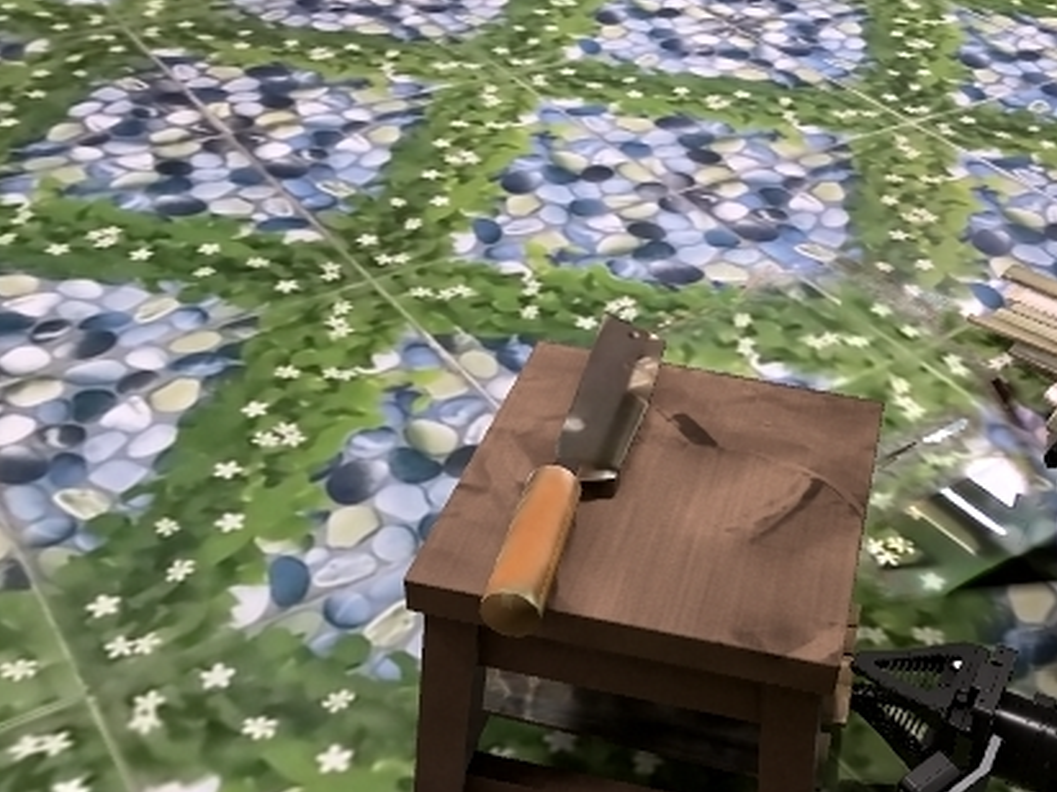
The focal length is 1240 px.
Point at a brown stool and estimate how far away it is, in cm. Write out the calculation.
Pixel: (744, 626)
Edge pixels: (406, 603), (837, 674)
Size in pixels = √((837 − 406)² + (674 − 603)²) = 437 px
Actual size ≈ 23.9 cm
Distance from the camera = focal length × actual size / size in pixels = 1240 × 23.9 / 437 = 67.8 cm
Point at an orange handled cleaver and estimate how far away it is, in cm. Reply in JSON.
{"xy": [626, 363], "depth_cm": 83.8}
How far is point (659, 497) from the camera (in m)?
0.74
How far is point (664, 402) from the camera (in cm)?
81.4
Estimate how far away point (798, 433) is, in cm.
79.8
